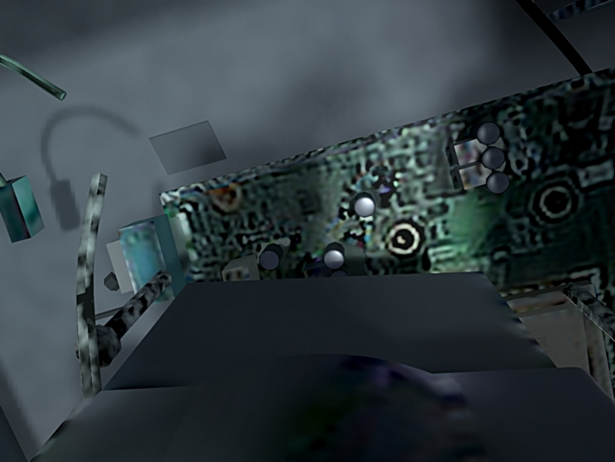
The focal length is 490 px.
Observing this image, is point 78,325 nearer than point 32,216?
Yes

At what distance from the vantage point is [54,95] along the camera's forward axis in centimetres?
9.1

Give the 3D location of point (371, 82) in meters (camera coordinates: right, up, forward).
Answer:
(0.020, 0.046, 0.151)

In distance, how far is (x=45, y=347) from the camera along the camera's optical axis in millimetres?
178

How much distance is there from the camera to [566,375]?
0.067 metres

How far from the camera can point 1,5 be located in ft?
0.493

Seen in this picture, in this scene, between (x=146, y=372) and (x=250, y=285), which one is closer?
(x=146, y=372)

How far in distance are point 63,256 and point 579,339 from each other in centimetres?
17.2

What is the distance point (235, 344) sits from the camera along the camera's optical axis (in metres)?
0.092

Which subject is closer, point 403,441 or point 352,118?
point 403,441

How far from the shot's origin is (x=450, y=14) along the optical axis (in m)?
0.145

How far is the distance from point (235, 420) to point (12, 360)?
0.158m

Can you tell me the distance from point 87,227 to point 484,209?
11.5 cm

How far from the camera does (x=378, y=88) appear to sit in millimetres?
151

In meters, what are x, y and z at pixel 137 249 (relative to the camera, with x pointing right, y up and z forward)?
(-0.053, -0.006, 0.152)

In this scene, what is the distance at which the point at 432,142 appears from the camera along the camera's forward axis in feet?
0.491

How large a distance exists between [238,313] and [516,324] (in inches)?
2.21
